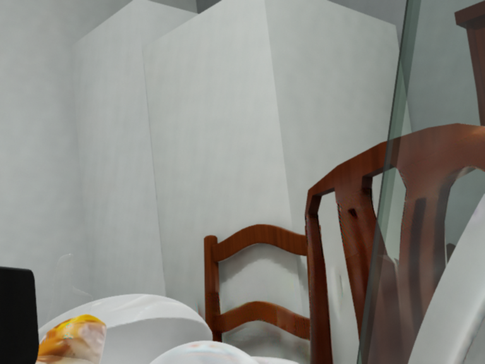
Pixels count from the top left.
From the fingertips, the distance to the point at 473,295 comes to 4.2cm.
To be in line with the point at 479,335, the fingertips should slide 4.0cm right.
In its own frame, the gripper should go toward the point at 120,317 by 11.7cm left and 17.3cm down.
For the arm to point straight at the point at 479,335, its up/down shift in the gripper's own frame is 1.2cm down.
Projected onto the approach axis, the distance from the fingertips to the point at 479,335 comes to 1.6cm.
